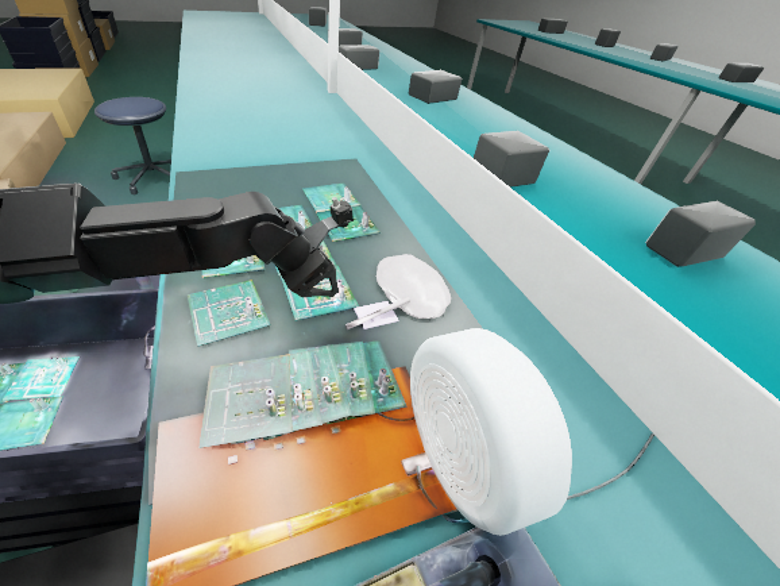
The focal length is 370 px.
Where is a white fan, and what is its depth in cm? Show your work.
Position in the image: (466, 440)
Opposite edges: (479, 527), (500, 336)
Apparent span = √((500 − 479)² + (527 − 336)²) = 192 px
True span ≈ 19.0 cm
Distance from the camera = focal length × true span ÷ apparent span = 370 × 19.0 ÷ 192 = 36.6 cm
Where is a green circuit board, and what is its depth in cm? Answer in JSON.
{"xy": [24, 415], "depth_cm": 87.2}
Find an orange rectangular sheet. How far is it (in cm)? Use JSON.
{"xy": [261, 500], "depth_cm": 44.2}
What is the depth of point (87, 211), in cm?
42.6
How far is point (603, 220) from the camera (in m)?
0.996
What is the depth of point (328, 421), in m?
0.506
